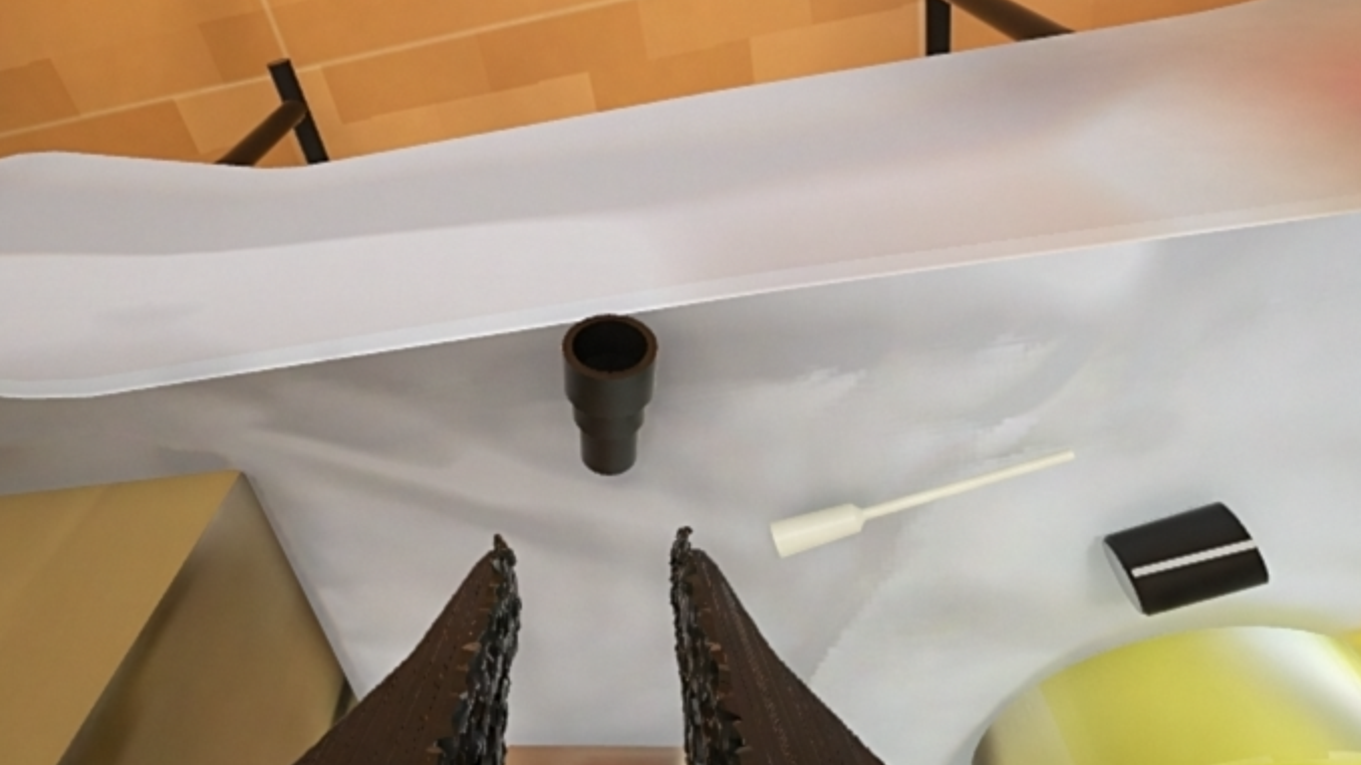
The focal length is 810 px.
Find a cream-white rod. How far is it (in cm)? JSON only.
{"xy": [813, 523], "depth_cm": 18.2}
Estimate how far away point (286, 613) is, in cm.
19.0
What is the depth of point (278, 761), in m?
0.177
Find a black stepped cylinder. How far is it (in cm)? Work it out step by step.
Location: (623, 388)
Opposite edges: (566, 394), (653, 394)
Size in the image = 653 − 566 = 87 px
True size ≈ 1.7 cm
Depth = focal length × true size / size in the image = 810 × 1.7 / 87 = 15.8 cm
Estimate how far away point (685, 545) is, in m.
0.126
